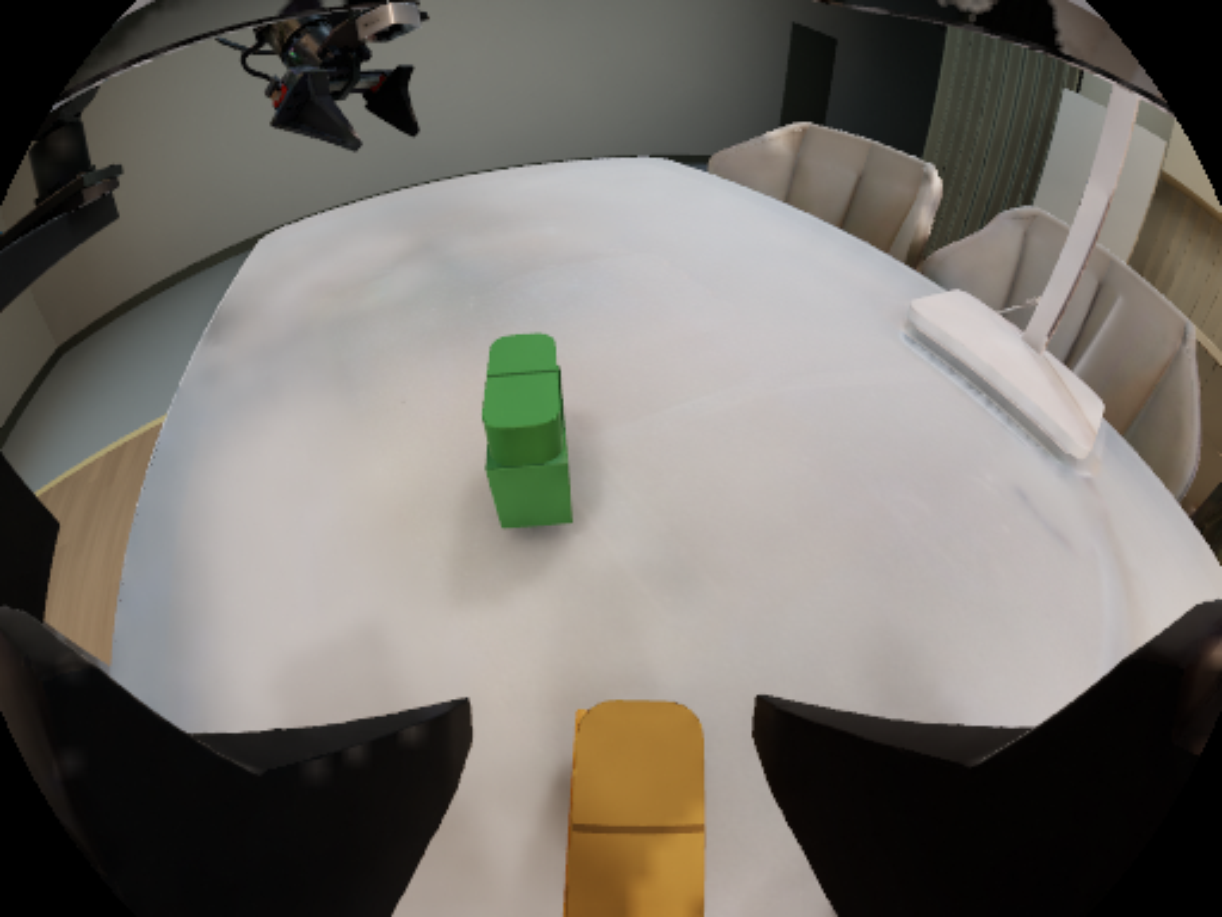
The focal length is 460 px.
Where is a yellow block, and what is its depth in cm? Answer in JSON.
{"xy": [643, 808], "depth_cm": 7.4}
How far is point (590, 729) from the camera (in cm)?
8.6
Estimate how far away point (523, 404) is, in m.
0.157
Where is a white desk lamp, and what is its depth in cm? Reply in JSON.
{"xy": [994, 335], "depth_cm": 31.3}
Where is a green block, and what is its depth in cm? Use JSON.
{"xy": [533, 500], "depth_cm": 17.7}
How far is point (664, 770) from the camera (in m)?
0.080
